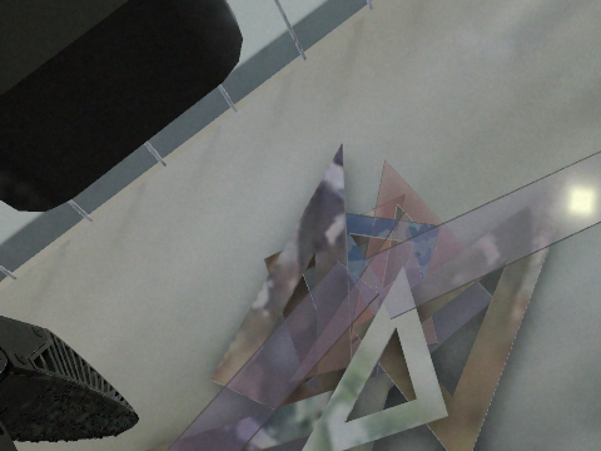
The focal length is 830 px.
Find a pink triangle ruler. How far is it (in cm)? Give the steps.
Pixel: (407, 198)
Edges: (385, 217), (414, 190)
Apparent span = √((414 − 385)² + (217 − 190)²) = 40 px
Actual span ≈ 2.0 cm
Distance = focal length × actual span ÷ apparent span = 830 × 2.0 ÷ 40 = 41.5 cm
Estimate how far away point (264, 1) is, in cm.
50.8
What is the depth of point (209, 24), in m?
0.124
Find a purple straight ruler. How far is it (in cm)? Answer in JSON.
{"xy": [306, 332], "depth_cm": 37.9}
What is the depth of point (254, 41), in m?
0.493
